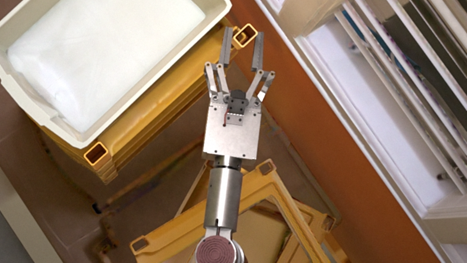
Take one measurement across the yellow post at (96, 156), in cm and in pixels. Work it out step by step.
Real size ≈ 3.4 cm
Edge pixels: (89, 163), (106, 148)
Size in pixels = √((106 − 89)² + (163 − 148)²) = 23 px
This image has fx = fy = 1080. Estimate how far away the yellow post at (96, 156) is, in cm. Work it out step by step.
Distance from the camera = focal length × real size / size in pixels = 1080 × 3.4 / 23 = 159.7 cm
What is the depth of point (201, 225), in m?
2.206
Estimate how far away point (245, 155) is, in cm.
163.3
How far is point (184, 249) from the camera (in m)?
2.224
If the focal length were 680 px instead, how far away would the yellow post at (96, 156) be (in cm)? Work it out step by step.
Distance from the camera = focal length × real size / size in pixels = 680 × 3.4 / 23 = 100.5 cm
